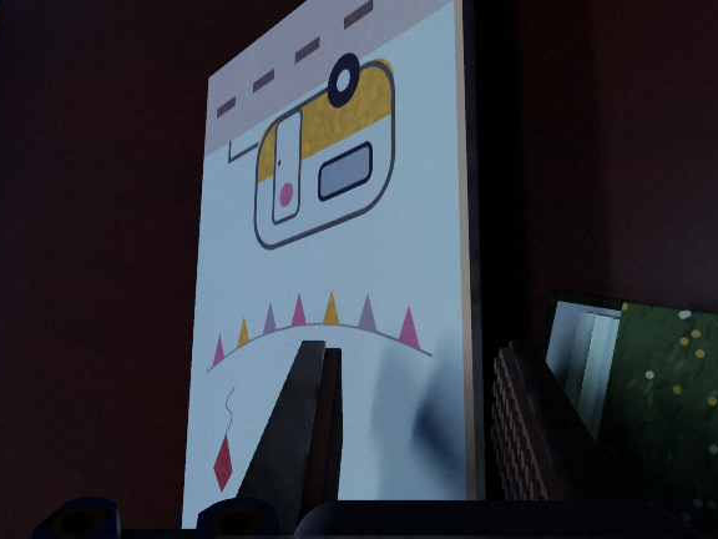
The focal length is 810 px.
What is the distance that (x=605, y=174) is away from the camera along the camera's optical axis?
19.2 cm

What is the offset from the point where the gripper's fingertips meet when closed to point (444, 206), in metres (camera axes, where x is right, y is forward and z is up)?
(0.007, 0.020, 0.038)

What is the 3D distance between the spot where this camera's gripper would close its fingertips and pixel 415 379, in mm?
19

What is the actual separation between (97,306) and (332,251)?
7.74 inches

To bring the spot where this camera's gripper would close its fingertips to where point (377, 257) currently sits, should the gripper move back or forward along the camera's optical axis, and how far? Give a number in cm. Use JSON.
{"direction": "forward", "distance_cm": 3.7}

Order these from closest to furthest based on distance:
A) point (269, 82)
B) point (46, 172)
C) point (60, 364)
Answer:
1. point (269, 82)
2. point (60, 364)
3. point (46, 172)

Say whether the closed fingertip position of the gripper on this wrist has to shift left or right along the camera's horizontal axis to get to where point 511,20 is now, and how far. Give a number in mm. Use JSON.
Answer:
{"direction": "right", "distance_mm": 31}

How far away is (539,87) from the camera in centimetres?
21.1

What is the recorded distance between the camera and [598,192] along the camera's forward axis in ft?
0.631

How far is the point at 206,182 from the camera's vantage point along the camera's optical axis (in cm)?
27.8

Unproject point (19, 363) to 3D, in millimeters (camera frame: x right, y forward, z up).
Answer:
(-173, 422, -48)

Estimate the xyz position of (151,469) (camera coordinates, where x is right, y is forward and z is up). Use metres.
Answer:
(-0.079, 0.313, -0.076)

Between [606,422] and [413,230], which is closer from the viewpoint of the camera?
[606,422]

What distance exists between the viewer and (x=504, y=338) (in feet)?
0.672

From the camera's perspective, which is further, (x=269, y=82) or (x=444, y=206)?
(x=269, y=82)

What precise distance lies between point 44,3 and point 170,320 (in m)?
0.272

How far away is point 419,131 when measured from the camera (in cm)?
18.7

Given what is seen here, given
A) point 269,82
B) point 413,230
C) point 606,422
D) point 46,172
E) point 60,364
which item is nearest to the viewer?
point 606,422

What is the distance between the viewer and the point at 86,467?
1.150 feet

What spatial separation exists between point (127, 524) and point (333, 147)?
0.185m

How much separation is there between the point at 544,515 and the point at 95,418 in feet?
1.099

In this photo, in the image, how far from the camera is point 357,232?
20.1 centimetres

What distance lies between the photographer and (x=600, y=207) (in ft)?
0.628

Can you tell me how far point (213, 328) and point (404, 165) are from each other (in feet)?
0.319

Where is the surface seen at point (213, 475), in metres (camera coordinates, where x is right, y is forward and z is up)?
(-0.043, 0.242, -0.061)

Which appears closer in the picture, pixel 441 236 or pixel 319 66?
pixel 441 236

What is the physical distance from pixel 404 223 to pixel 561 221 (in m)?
0.041
